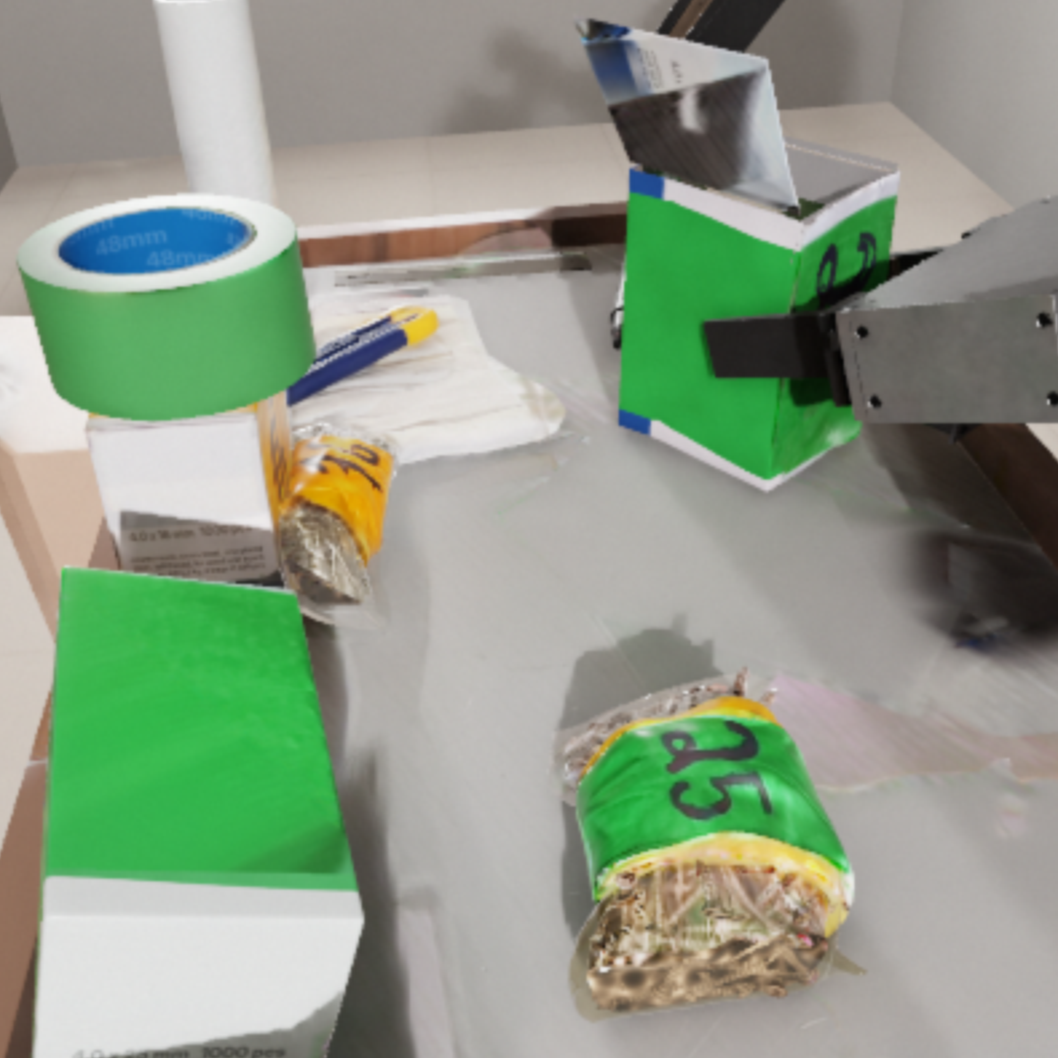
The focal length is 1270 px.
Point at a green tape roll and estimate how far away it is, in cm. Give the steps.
Position in the image: (145, 304)
Opposite edges: (37, 330), (304, 284)
Size in pixels = sqrt((304 - 37)^2 + (330 - 284)^2) = 271 px
True size ≈ 10.0 cm
Depth = focal length * true size / size in pixels = 1270 * 10.0 / 271 = 46.9 cm
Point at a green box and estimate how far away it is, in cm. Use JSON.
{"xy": [145, 751], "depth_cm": 30.7}
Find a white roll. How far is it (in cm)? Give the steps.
Position in the image: (218, 14)
Opposite edges: (171, 105), (262, 92)
Size in pixels = sqrt((262 - 171)^2 + (105 - 92)^2) = 92 px
True size ≈ 4.9 cm
Depth = focal length * true size / size in pixels = 1270 * 4.9 / 92 = 67.6 cm
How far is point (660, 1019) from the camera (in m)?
0.363
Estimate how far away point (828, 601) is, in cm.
51.5
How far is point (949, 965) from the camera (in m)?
0.372
